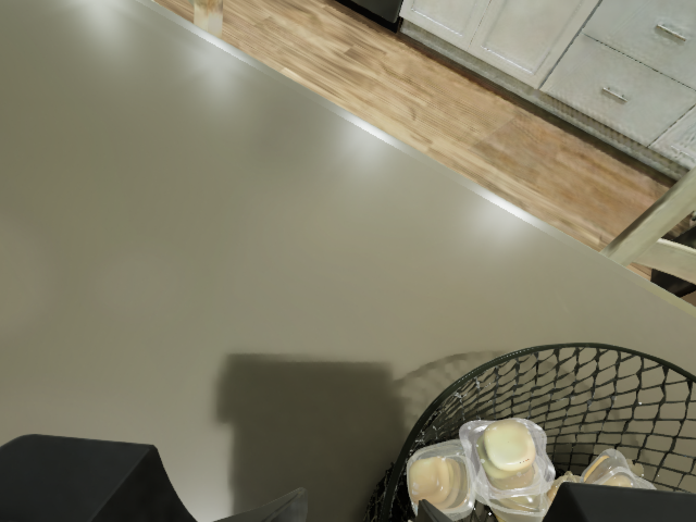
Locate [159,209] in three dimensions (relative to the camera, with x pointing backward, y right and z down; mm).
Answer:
(-287, -140, -38)

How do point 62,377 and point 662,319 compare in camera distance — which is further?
point 662,319

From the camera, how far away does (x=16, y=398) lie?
210 mm

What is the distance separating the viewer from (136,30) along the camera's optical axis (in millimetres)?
384

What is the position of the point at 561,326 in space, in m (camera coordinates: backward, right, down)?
(-0.305, 0.172, 0.053)

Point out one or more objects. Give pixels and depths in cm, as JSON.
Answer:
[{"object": "wooden chair", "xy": [693, 191], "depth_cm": 41.6}, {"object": "black mesh bin", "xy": [394, 477], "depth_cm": 12.6}]

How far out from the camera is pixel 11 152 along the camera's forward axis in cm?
28.6

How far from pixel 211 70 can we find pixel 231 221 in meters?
0.183

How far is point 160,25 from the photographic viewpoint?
396mm

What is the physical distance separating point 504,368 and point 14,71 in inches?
18.25

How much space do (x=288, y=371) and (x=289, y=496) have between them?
12.4 centimetres

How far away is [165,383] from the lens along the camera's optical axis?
0.748 feet

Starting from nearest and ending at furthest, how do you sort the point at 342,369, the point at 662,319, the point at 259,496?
the point at 259,496
the point at 342,369
the point at 662,319

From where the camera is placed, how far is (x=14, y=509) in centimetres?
4.0

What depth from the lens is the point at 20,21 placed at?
1.176ft

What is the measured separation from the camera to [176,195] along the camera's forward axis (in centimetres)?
29.6

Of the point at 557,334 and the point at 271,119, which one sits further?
the point at 271,119

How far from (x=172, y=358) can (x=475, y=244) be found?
250 millimetres
